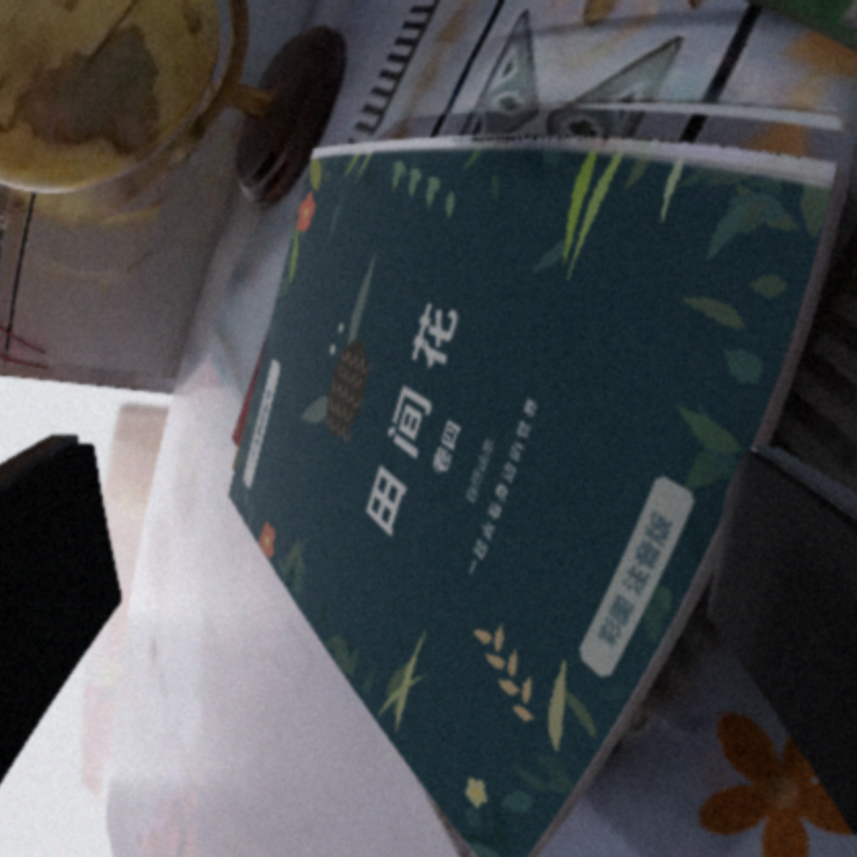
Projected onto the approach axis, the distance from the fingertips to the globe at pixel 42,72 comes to 22 centimetres.
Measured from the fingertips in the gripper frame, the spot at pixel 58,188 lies 22 centimetres to the left, 9 centimetres up and 29 centimetres forward.
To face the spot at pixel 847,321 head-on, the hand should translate 10 centimetres to the right and 3 centimetres up.
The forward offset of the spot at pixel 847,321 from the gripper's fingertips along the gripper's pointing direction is 5 centimetres.
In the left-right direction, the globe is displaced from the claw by 19 centimetres to the left.
